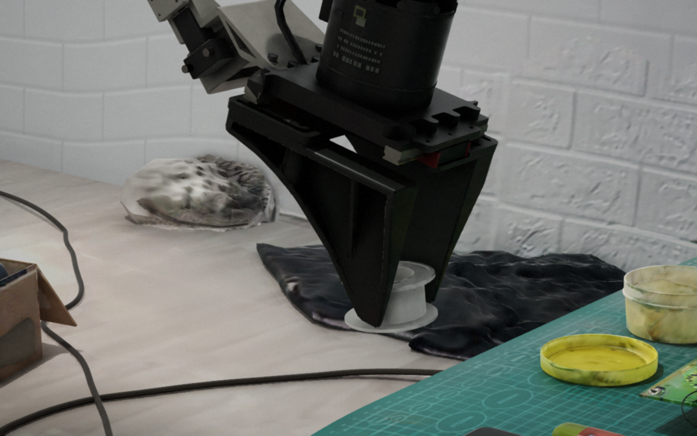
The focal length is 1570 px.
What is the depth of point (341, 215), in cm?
74.7
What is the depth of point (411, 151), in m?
0.718
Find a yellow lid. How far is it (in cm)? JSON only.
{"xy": [586, 369], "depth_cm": 95.5}
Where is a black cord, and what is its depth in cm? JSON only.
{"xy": [370, 372], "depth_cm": 159.9}
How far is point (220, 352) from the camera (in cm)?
168.0
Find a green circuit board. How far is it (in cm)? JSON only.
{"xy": [674, 384], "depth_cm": 86.9}
